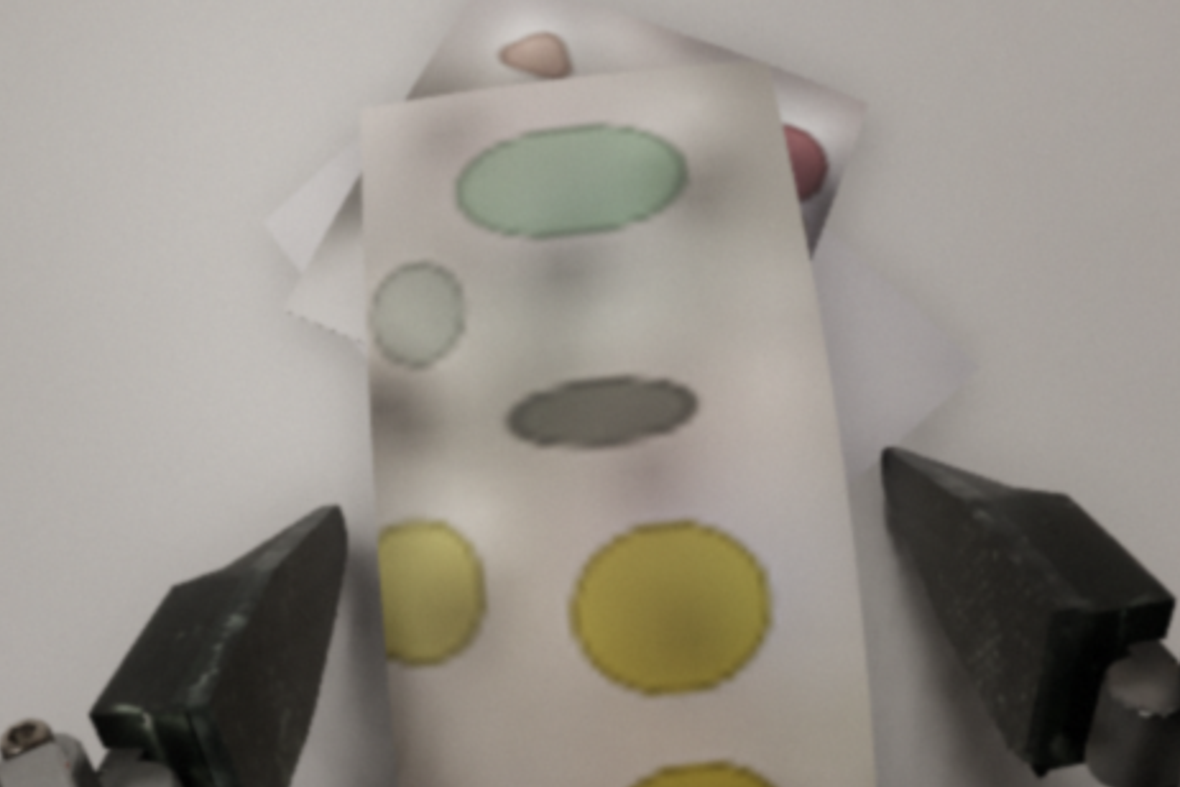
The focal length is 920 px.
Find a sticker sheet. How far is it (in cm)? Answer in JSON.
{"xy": [655, 387], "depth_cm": 13.8}
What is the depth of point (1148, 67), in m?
0.15
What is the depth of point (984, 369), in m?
0.14
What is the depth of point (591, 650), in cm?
13.4
